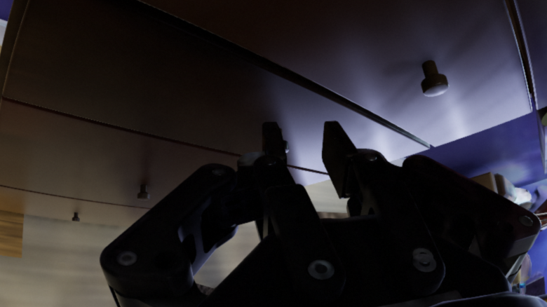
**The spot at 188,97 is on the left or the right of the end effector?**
left

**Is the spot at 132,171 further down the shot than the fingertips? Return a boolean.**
true

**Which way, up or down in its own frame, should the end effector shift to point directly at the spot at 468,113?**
down

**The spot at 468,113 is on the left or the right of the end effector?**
right

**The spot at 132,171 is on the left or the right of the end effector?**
left

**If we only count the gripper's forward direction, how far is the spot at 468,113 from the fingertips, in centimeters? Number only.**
6.5

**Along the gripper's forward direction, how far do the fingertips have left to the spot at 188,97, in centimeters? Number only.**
3.3

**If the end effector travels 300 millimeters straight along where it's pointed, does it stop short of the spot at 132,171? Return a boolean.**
false

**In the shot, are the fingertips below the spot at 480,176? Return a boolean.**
false

